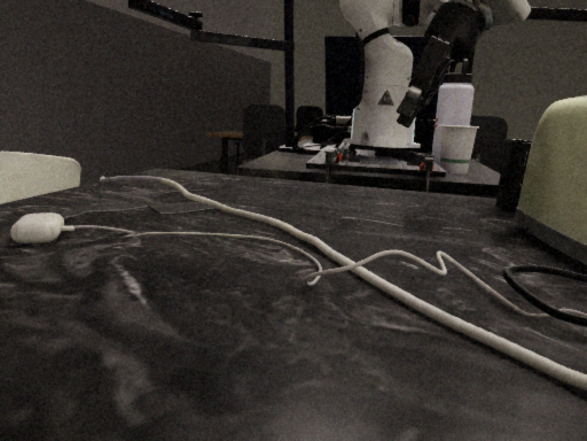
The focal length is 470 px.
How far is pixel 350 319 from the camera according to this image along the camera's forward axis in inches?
13.55

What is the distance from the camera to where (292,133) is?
144.4cm

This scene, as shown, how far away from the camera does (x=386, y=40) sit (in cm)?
106.5

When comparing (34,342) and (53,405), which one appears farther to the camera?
(34,342)

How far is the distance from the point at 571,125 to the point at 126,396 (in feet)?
1.723

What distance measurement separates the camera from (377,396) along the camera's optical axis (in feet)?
0.833

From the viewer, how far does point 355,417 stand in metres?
0.236

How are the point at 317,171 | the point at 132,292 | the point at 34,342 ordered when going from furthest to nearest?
1. the point at 317,171
2. the point at 132,292
3. the point at 34,342

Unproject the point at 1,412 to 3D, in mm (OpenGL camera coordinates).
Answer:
(-140, -92, -226)

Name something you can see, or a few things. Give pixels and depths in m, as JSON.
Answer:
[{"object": "thick white cable", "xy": [523, 353], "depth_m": 0.293}, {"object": "flat grey utensil", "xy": [171, 210], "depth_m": 0.635}, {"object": "white rounded block", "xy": [24, 227], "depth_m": 0.468}, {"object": "thin white cable", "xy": [380, 254], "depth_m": 0.333}, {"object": "paper cup", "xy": [463, 139], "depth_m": 1.073}, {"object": "black power cord", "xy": [558, 272], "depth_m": 0.425}]

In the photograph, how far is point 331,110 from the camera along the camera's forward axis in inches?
65.54

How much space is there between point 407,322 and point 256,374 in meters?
0.131

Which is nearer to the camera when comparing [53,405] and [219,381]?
[53,405]

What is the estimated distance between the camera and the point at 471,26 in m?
0.661

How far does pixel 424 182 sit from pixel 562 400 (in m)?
0.754

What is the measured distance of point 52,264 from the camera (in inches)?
16.67

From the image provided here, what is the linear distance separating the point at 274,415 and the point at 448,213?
1.844ft

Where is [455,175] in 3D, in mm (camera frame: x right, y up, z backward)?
(373, 104, -1083)
